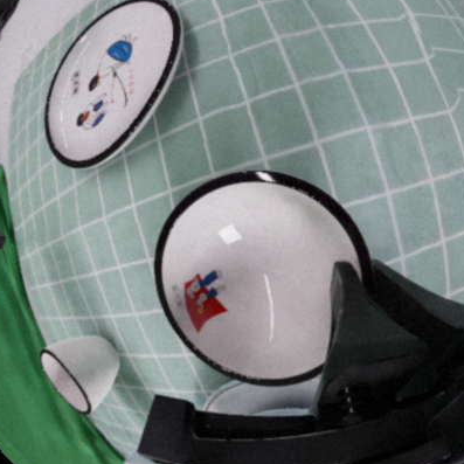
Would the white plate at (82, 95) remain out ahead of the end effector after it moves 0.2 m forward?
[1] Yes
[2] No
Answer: 2
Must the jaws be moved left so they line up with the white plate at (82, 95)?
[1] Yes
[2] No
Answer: 1
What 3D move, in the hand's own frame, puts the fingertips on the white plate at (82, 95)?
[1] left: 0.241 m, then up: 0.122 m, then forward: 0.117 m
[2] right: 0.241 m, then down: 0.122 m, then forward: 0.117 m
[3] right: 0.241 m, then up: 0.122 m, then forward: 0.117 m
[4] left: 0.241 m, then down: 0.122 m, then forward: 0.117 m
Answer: 1
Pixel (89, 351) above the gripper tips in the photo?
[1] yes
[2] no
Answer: 2
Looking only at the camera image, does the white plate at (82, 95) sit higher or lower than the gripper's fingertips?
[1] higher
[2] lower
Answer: 1
